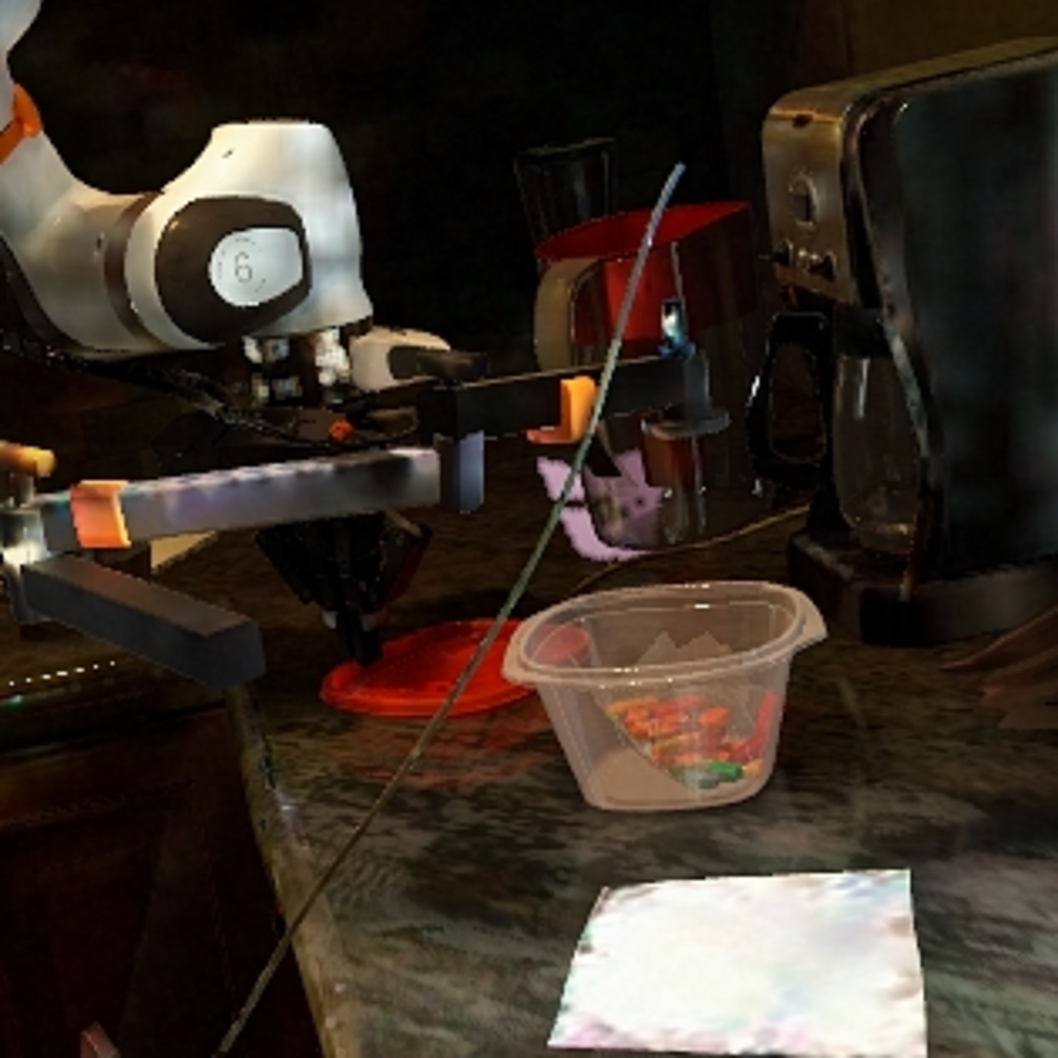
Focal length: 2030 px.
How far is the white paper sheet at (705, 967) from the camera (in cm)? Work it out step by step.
Actual span ~ 15.6 cm
Edges: (570, 967), (919, 967)
Span in pixels = 919 - 570 = 349 px
Depth = focal length * actual span / span in pixels = 2030 * 15.6 / 349 = 90.7 cm
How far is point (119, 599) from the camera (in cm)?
73.8
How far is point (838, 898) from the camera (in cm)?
95.2
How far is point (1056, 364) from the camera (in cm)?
126.4
